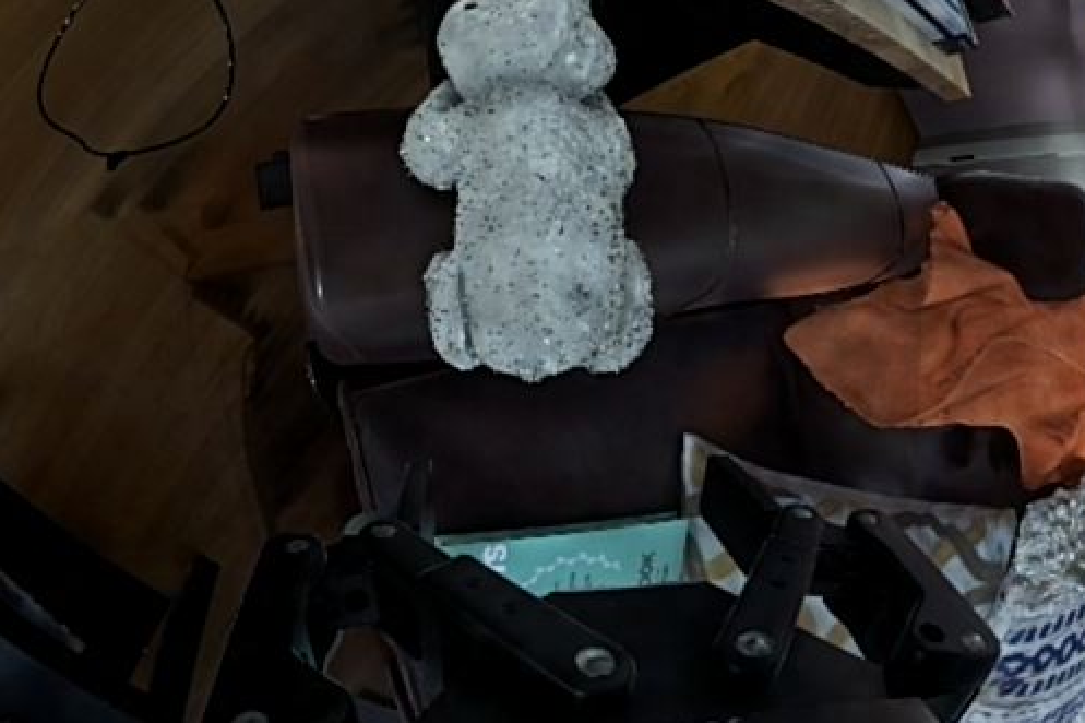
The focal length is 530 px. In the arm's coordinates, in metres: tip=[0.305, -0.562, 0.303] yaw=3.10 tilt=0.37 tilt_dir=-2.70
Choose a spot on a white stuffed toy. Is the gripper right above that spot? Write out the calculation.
White stuffed toy: at (511, 66)
Spot straight below the gripper: (388, 370)
Offset right in the image: about -0.008 m (measured parallel to the ground, though from here the point appears right of the landing spot)
Offset up in the image: about 0.143 m
Image right, in the arm's axes = (cos(yaw), sin(yaw)) = (cos(3.10), sin(3.10)) = (-0.999, 0.042)
Image up, in the arm's axes = (-sin(yaw), cos(yaw)) = (-0.042, -0.999)
Move = offset right * image right + offset up * image up = -0.008 * (-0.999, 0.042) + 0.143 * (-0.042, -0.999) = (0.002, -0.143) m
New position = tip + move = (0.305, -0.562) + (0.002, -0.143) = (0.307, -0.705) m
Length of the move = sqrt(0.002^2 + (-0.143)^2) = 0.143 m
Lined up (within 0.02 m)? 0.143 >= 0.02, so no
